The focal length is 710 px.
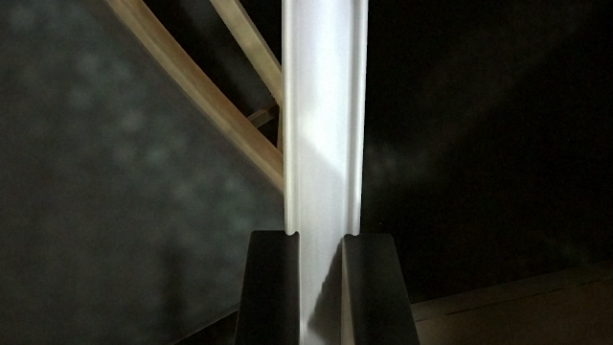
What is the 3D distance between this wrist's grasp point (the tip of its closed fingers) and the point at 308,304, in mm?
3

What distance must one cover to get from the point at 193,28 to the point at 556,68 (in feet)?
1.756

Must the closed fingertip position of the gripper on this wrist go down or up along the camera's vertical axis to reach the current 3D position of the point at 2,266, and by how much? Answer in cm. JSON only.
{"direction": "down", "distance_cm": 4.3}

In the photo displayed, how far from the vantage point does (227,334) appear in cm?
118.9

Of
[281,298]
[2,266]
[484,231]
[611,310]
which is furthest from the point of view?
[484,231]

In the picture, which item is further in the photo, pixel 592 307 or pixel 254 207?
pixel 592 307

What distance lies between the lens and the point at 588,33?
3.370 feet

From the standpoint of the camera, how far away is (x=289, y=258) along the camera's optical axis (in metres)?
0.093

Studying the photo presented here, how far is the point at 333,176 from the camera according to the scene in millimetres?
98

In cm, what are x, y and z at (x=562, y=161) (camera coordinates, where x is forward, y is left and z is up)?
(109.4, -39.7, 1.7)

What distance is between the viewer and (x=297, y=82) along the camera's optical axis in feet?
0.306

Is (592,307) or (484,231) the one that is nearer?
(592,307)

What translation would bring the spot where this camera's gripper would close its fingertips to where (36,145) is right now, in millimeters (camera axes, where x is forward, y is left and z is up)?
(315, 163, 34)

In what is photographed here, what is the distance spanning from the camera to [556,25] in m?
1.023

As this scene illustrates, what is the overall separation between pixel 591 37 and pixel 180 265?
31.30 inches

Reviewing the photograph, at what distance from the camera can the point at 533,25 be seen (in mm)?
1022

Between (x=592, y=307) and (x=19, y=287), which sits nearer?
(x=19, y=287)

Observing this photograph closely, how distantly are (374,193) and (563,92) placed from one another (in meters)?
0.320

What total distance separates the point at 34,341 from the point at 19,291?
0.151 ft

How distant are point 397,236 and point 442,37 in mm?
320

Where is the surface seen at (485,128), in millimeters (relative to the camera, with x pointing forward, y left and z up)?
(1074, -271, 66)

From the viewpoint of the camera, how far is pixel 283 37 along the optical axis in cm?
8.9

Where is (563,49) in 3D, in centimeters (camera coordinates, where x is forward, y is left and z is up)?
(103.5, -37.7, 18.0)

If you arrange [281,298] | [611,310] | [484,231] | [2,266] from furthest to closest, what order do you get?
[484,231]
[611,310]
[2,266]
[281,298]

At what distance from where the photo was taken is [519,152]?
1.088 metres

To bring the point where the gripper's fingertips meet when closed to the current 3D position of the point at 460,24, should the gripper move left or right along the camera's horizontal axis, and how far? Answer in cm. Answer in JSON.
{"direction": "right", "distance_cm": 22.0}

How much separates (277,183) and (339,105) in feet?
1.350
